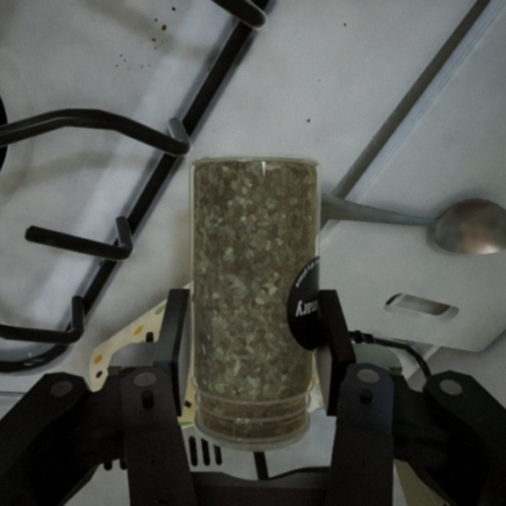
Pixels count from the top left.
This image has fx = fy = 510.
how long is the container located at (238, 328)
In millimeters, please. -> 86 mm.
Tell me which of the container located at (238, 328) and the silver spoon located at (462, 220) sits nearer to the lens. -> The container.
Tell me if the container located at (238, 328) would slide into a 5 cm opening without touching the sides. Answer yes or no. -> Yes.
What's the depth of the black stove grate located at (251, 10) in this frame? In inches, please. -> 7.2 in.
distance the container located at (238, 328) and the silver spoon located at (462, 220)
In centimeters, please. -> 25.1 cm.
